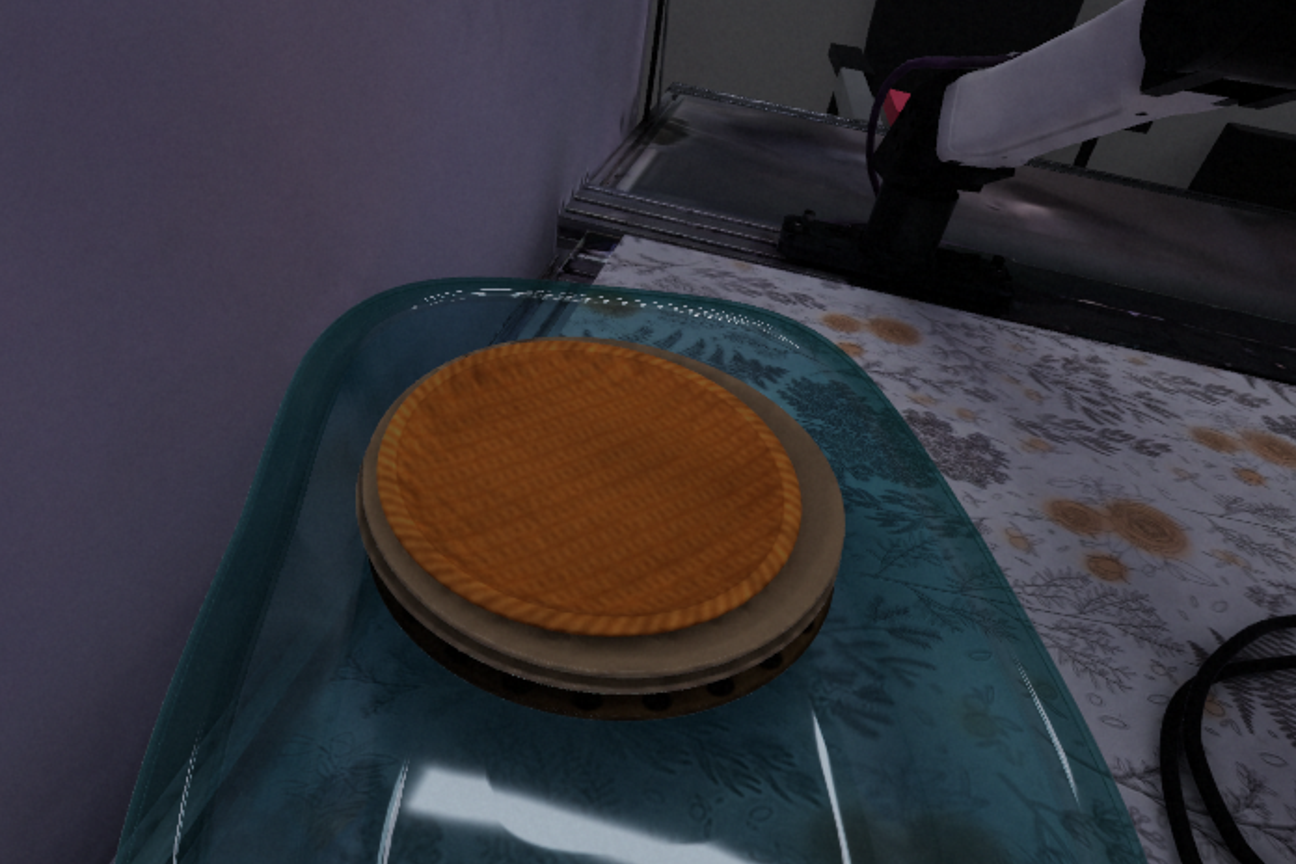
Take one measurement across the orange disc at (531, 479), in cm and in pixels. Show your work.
Actual size ≈ 17.4 cm
Edge pixels: (378, 454), (800, 524)
Size in pixels = √((800 − 378)² + (524 − 454)²) = 428 px
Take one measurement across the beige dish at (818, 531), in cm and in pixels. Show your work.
Actual size ≈ 19.4 cm
Edge pixels: (365, 507), (843, 507)
Size in pixels = 843 − 365 = 478 px
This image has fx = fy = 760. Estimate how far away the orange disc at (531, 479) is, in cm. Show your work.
Distance = focal length × actual size ÷ size in pixels = 760 × 17.4 ÷ 428 = 30.9 cm
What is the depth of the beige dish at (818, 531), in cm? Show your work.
Distance = focal length × actual size ÷ size in pixels = 760 × 19.4 ÷ 478 = 30.8 cm
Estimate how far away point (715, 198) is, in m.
0.750
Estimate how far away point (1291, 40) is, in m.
0.307
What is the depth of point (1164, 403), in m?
0.545
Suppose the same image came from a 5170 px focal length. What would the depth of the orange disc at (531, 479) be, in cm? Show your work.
Distance = focal length × actual size ÷ size in pixels = 5170 × 17.4 ÷ 428 = 210.2 cm
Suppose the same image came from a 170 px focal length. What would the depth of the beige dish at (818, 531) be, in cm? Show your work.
Distance = focal length × actual size ÷ size in pixels = 170 × 19.4 ÷ 478 = 6.9 cm
